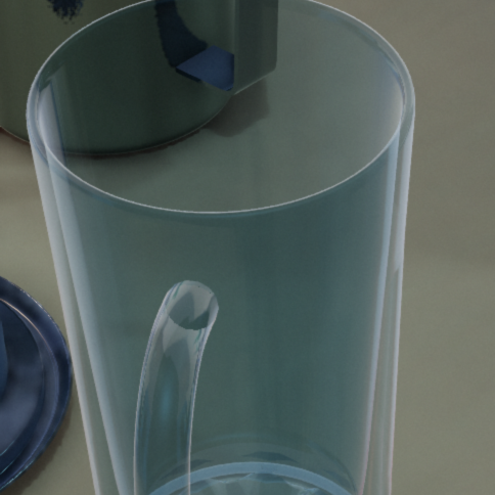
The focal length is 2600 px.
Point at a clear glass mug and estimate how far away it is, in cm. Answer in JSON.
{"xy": [214, 135], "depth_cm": 50.9}
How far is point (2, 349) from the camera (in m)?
0.562
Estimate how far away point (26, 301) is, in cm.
59.2
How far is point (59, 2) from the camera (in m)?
0.621
